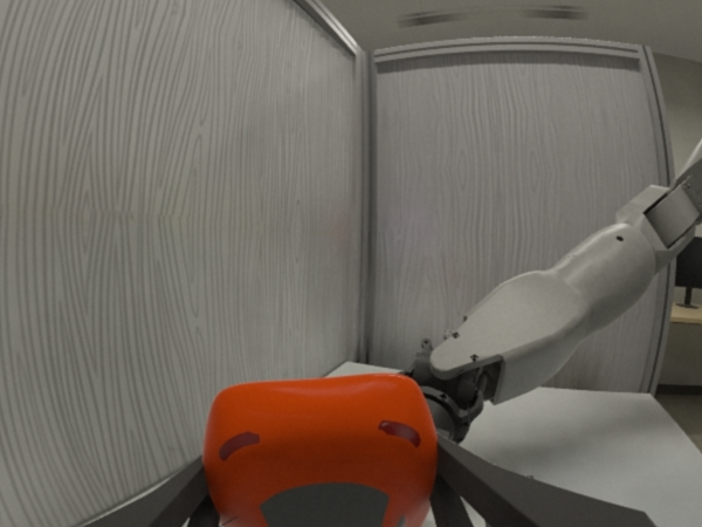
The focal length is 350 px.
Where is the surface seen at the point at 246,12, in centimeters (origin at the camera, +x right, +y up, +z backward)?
(-14.4, 37.3, -40.3)

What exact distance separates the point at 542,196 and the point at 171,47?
2.293 feet

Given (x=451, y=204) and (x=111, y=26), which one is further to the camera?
(x=451, y=204)

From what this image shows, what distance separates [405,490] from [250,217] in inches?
16.61

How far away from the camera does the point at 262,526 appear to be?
83 mm

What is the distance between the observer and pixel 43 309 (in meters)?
0.202

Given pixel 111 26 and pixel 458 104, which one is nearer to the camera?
pixel 111 26

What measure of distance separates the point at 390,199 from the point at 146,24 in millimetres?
616

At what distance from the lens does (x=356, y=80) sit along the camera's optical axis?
0.737 metres

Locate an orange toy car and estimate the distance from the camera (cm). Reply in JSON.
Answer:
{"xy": [332, 446], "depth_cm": 7.9}

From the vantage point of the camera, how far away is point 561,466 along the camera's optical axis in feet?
1.101

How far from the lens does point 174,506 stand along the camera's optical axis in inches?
2.33

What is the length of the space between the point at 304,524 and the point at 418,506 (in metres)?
0.037

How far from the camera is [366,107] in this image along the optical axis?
78.5 centimetres

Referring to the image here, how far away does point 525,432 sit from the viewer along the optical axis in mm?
433

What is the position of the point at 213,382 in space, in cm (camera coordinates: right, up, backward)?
(-17.1, -14.8, -39.3)

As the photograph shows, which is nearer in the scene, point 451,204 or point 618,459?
point 618,459

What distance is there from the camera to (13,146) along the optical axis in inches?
6.52
